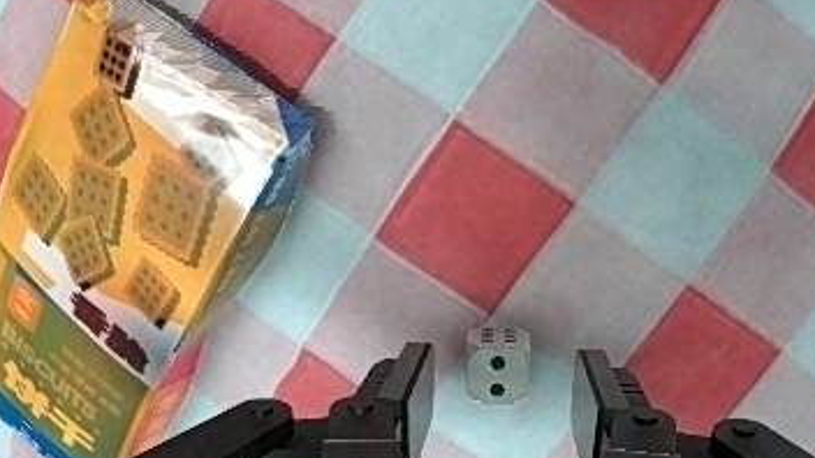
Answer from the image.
EE vertical move in image to aim at the spot at pixel <559, 422>: Down.
claw tip to the small white die distance: 0.008m.
sensor-to-spot at pixel <559, 422> distance: 0.176m.
required lateral move for the spot at pixel <559, 422>: Right.
